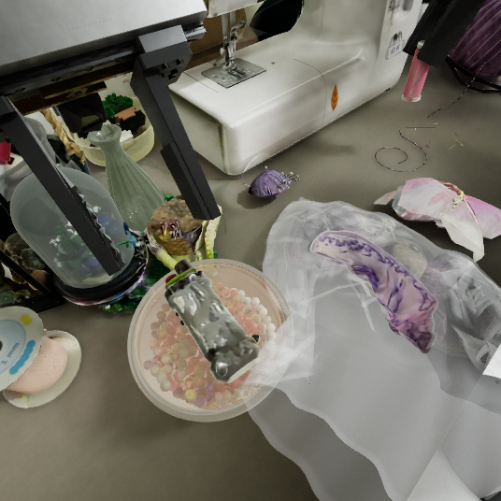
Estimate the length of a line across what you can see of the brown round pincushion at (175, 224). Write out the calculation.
True size ≈ 5.8 cm
Edges: (161, 204), (195, 251)
Size in the image = √((195 − 161)² + (251 − 204)²) = 58 px
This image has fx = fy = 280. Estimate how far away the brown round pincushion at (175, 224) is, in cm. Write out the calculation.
Depth = focal length × true size ÷ size in the image = 280 × 5.8 ÷ 58 = 28.0 cm
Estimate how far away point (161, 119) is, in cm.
14.8
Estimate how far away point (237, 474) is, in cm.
20.5
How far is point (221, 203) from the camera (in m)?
0.36
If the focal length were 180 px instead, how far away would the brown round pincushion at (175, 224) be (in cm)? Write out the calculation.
Depth = focal length × true size ÷ size in the image = 180 × 5.8 ÷ 58 = 18.0 cm
